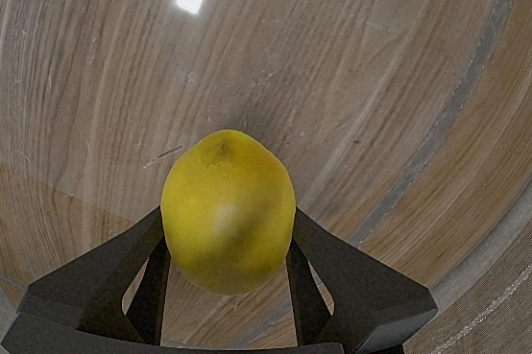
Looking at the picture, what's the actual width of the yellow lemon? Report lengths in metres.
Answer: 0.05
